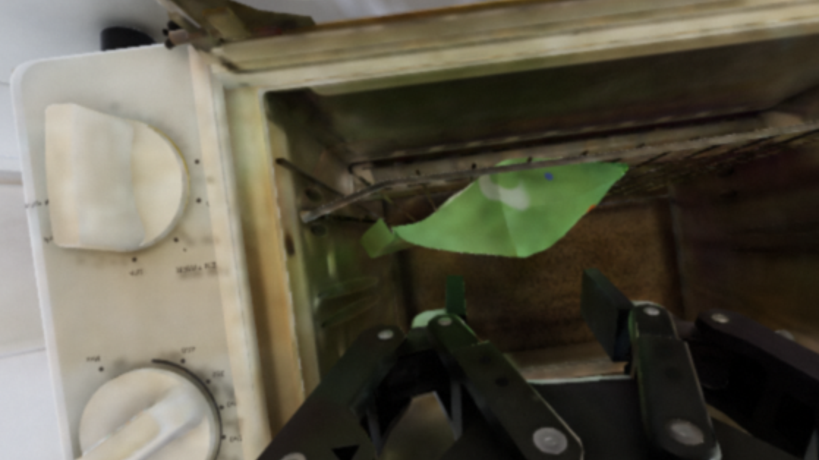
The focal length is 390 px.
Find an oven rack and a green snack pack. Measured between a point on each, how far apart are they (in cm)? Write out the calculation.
Oven rack: at (579, 158), depth ≈ 13.7 cm
Green snack pack: at (556, 202), depth ≈ 14.1 cm
Gap in the image plane ≈ 1.6 cm
Depth gap = 14.1 - 13.7 = 0.4 cm
Distance = √(gap in the image plane² + depth gap²) = √(1.6² + 0.4²) = 1.6 cm
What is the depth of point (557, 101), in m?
0.171
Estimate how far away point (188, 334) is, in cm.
11.8
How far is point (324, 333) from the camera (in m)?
0.155
